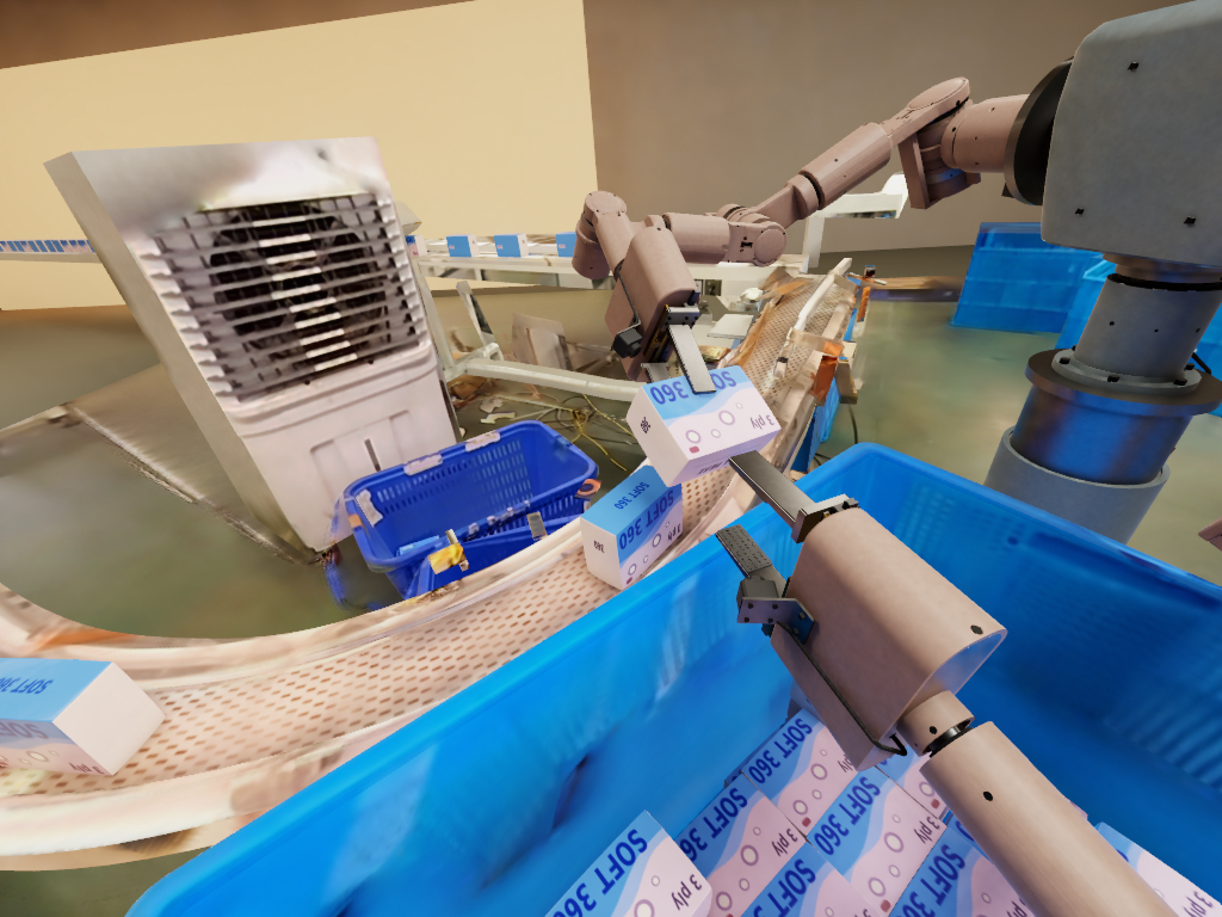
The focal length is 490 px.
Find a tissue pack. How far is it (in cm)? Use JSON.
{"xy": [39, 715], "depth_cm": 40.2}
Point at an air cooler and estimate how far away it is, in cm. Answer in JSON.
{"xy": [257, 233], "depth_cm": 131.2}
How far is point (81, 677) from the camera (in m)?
0.43
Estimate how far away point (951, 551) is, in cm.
59.4
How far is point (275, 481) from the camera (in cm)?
151.9
